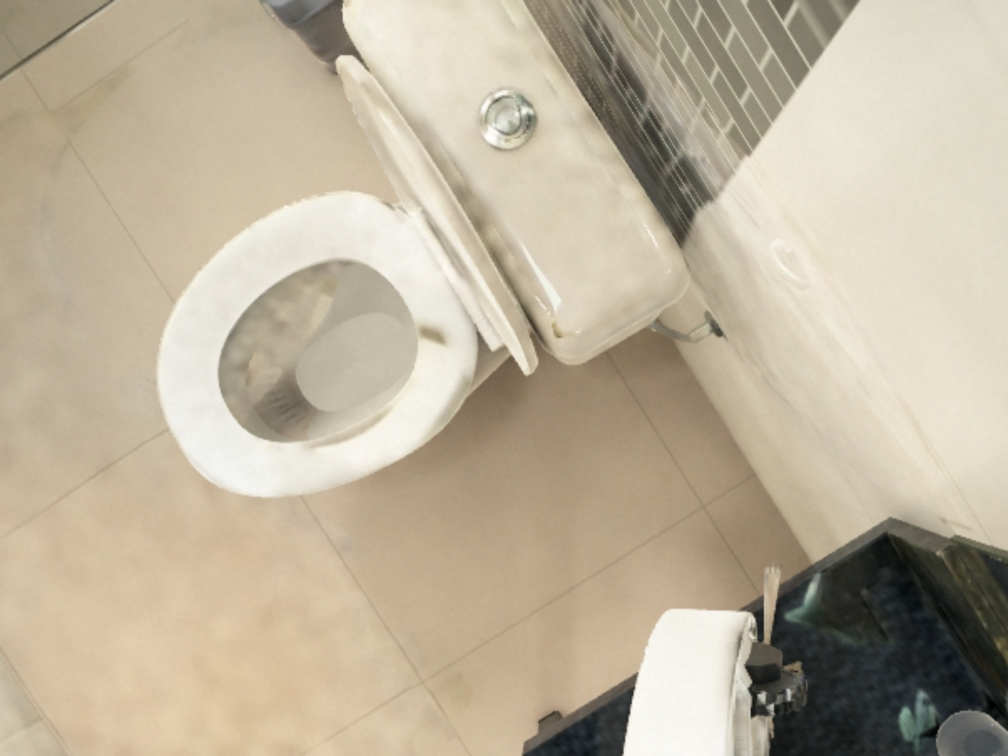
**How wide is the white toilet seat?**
16.9 inches

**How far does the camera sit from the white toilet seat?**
52.2 inches

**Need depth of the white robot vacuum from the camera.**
25.1 inches

